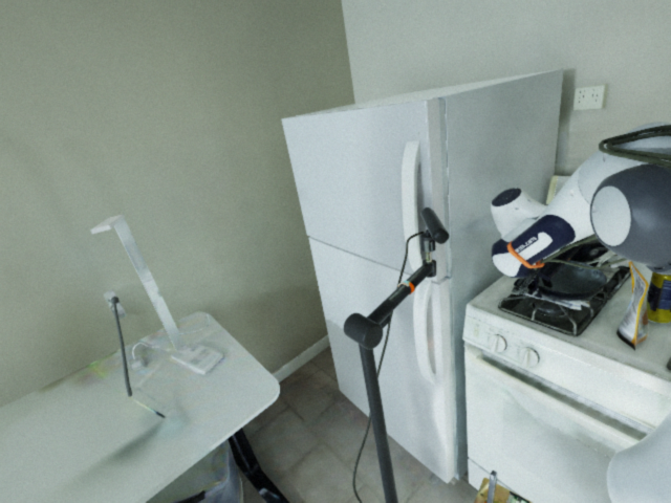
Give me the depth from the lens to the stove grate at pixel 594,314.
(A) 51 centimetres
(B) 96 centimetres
B
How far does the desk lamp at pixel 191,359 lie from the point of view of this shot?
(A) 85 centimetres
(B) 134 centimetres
B
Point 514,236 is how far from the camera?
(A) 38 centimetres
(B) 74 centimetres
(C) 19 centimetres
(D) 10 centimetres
B
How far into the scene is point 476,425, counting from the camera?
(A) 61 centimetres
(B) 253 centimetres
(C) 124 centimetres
C
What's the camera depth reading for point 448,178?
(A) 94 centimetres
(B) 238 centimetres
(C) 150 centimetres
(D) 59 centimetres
A
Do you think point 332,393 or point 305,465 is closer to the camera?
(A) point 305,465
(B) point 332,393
A
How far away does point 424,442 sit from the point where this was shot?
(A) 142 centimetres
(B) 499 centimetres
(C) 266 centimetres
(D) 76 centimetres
A
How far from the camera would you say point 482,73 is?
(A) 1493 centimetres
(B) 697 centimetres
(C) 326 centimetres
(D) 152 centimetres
D
